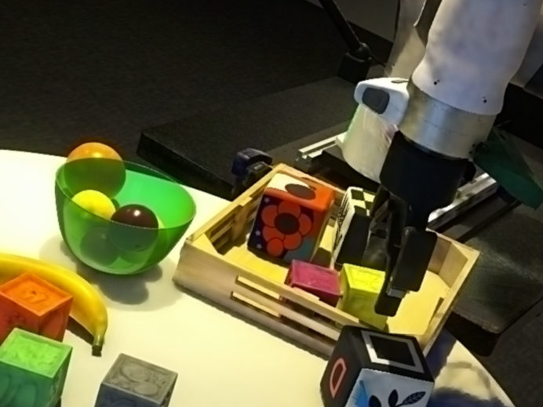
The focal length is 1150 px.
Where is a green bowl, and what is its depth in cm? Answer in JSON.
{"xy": [81, 234], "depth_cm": 117.6}
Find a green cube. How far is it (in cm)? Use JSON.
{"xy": [32, 372], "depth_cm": 95.3}
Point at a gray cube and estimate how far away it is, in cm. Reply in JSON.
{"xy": [132, 402], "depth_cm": 97.2}
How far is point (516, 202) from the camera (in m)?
1.88
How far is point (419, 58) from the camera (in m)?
1.57
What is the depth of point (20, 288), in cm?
105.8
